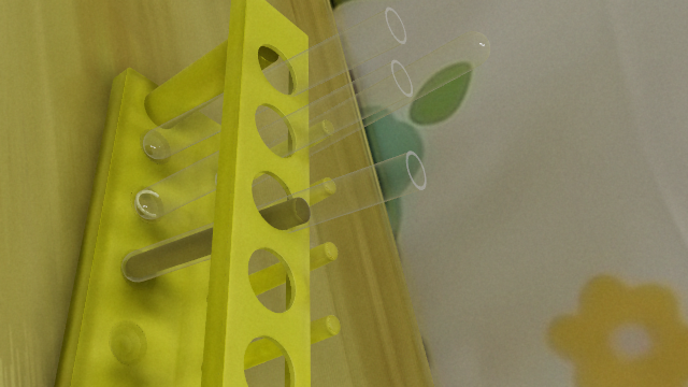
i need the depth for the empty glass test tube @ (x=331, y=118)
26.6 centimetres
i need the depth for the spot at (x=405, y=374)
45.4 centimetres
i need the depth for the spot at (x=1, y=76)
30.1 centimetres
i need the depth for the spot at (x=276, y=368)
36.5 centimetres
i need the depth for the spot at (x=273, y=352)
28.9 centimetres
